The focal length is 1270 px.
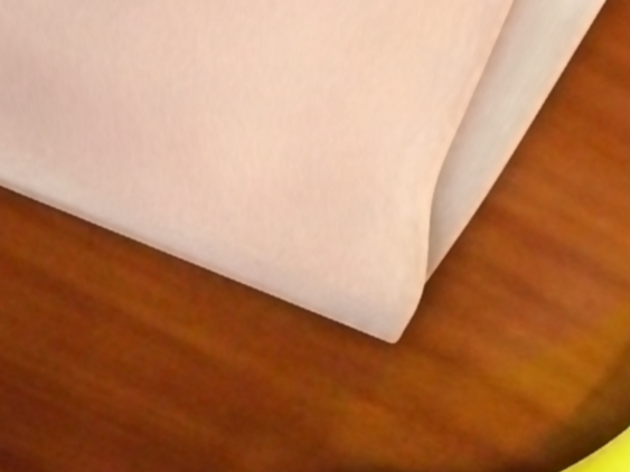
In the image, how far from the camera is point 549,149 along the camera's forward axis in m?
0.173

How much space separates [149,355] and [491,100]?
0.073 m

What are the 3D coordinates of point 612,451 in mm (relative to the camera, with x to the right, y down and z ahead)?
(45, 33, 190)

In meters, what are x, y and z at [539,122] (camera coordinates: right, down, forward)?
(0.030, -0.015, 0.171)

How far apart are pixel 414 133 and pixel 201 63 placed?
29mm

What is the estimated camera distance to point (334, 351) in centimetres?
20.0

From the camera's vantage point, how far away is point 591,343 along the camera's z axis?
192 millimetres

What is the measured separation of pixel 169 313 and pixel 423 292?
0.040 m

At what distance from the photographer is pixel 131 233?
0.183 meters

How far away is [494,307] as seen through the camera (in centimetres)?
19.0

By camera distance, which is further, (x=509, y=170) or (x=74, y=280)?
(x=74, y=280)

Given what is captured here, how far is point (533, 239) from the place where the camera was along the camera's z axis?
0.598ft

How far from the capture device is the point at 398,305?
0.184m

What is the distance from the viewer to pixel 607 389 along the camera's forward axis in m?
0.197

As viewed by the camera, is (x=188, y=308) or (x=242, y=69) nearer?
(x=242, y=69)

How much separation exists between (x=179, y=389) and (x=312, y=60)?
6.8 cm

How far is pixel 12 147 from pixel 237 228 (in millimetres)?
32

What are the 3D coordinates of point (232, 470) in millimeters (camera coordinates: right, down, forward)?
(-14, 40, 219)

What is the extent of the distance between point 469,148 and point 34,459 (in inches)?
3.93

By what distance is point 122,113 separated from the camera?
17.3cm

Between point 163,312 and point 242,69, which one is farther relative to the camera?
point 163,312
